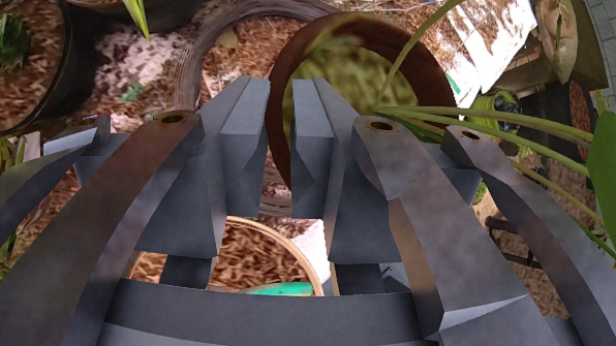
The left/right gap between the gripper fingers and the black plant pot @ (32, 48) measures 12 inches to the left.
The left/right gap between the gripper fingers and the wire coil @ (214, 22) measures 4 inches to the left.
The approach depth from the fingertips to the black plant pot @ (32, 48) is about 6 inches.
The gripper's remaining advance to be level with the wire coil @ (214, 22) is 11 inches.
